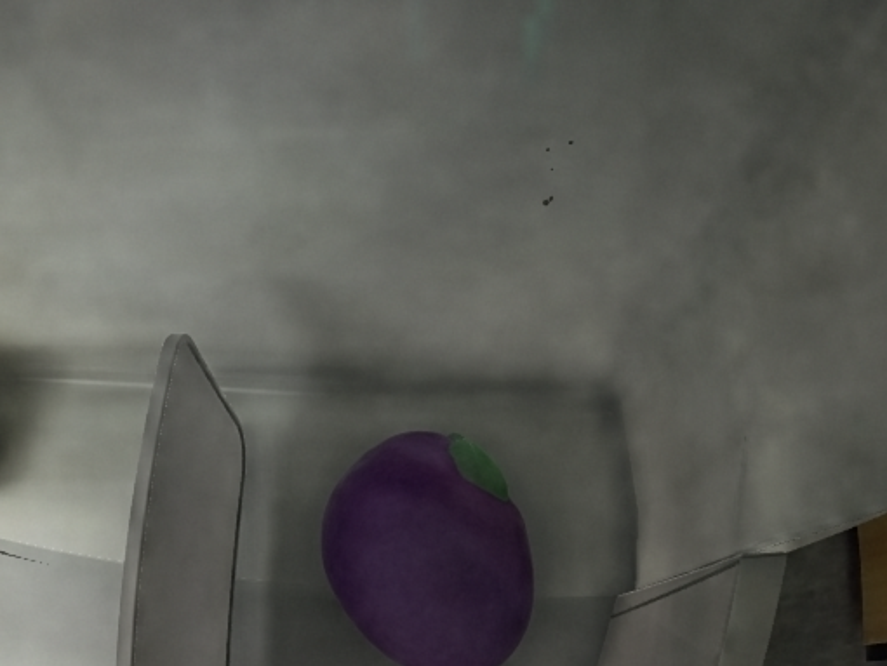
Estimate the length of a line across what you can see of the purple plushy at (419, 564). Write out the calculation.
Actual size ≈ 5.9 cm
Opposite edges: (338, 601), (523, 517)
Size in the image = √((523 − 338)² + (601 − 517)²) = 203 px
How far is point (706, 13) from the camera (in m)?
0.082
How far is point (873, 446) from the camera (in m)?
0.089
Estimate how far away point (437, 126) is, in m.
0.118
